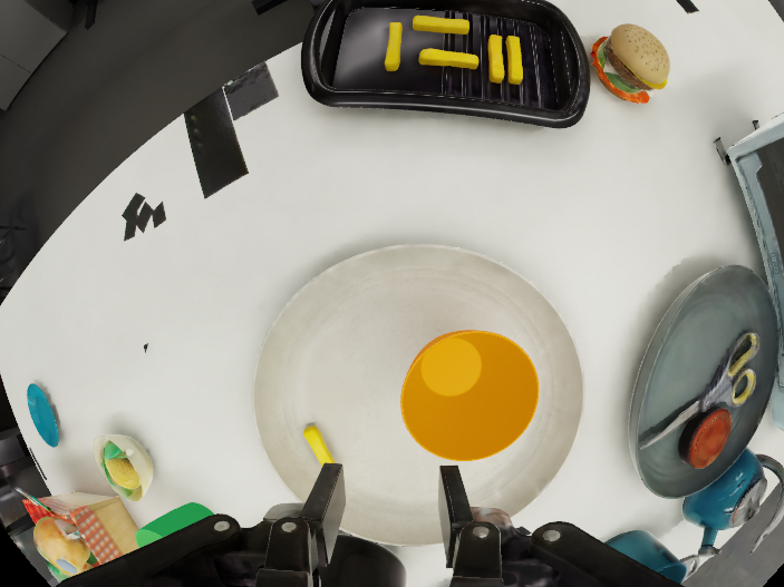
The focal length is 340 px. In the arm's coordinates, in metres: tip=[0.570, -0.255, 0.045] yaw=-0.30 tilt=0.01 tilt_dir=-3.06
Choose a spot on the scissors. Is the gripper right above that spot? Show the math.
Scissors: at (708, 399)
Spot straight below the gripper: (400, 383)
Error right in the picture ≈ 0.320 m
Error up in the picture ≈ -0.055 m
Picture right, in the arm's axes = (cos(yaw), sin(yaw)) = (cos(-0.30), sin(-0.30)) = (0.955, -0.296)
Picture up, in the arm's axes = (-sin(yaw), cos(yaw)) = (0.296, 0.955)
Move = error right × picture right + error up × picture up = 0.320 × (0.955, -0.296) + (-0.055) × (0.296, 0.955) = (0.289, -0.147) m
Goal = tip + move = (0.570, -0.255) + (0.289, -0.147) = (0.859, -0.402) m
Distance to move = √(0.289² + (-0.147)²) = 0.324 m
Lined up (within 0.02 m)? 0.324 ≥ 0.02, so no
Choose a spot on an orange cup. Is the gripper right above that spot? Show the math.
Orange cup: at (458, 407)
Spot straight below the gripper: (400, 383)
Error right in the picture ≈ 0.044 m
Error up in the picture ≈ -0.014 m
Picture right, in the arm's axes = (cos(yaw), sin(yaw)) = (cos(-0.30), sin(-0.30)) = (0.955, -0.296)
Picture up, in the arm's axes = (-sin(yaw), cos(yaw)) = (0.296, 0.955)
Move = error right × picture right + error up × picture up = 0.044 × (0.955, -0.296) + (-0.014) × (0.296, 0.955) = (0.038, -0.026) m
Goal = tip + move = (0.570, -0.255) + (0.038, -0.026) = (0.608, -0.281) m
Distance to move = √(0.038² + (-0.026)²) = 0.046 m
Lined up (within 0.02 m)? 0.046 ≥ 0.02, so no
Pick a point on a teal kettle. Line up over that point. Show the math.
Teal kettle: at (688, 501)
Spot straight below the gripper: (400, 383)
Error right in the picture ≈ 0.341 m
Error up in the picture ≈ -0.200 m
Picture right, in the arm's axes = (cos(yaw), sin(yaw)) = (cos(-0.30), sin(-0.30)) = (0.955, -0.296)
Picture up, in the arm's axes = (-sin(yaw), cos(yaw)) = (0.296, 0.955)
Move = error right × picture right + error up × picture up = 0.341 × (0.955, -0.296) + (-0.200) × (0.296, 0.955) = (0.266, -0.292) m
Goal = tip + move = (0.570, -0.255) + (0.266, -0.292) = (0.836, -0.547) m
Distance to move = √(0.266² + (-0.292)²) = 0.395 m
Lined up already (within 0.02 m)? 0.395 ≥ 0.02, so no
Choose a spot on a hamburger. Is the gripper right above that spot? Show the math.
Hamburger: at (623, 57)
Spot straight below the gripper: (400, 383)
Error right in the picture ≈ 0.201 m
Error up in the picture ≈ 0.274 m
Picture right, in the arm's axes = (cos(yaw), sin(yaw)) = (cos(-0.30), sin(-0.30)) = (0.955, -0.296)
Picture up, in the arm's axes = (-sin(yaw), cos(yaw)) = (0.296, 0.955)
Move = error right × picture right + error up × picture up = 0.201 × (0.955, -0.296) + 0.274 × (0.296, 0.955) = (0.273, 0.202) m
Goal = tip + move = (0.570, -0.255) + (0.273, 0.202) = (0.843, -0.053) m
Distance to move = √(0.273² + 0.202²) = 0.340 m
Lined up (within 0.02 m)? 0.340 ≥ 0.02, so no
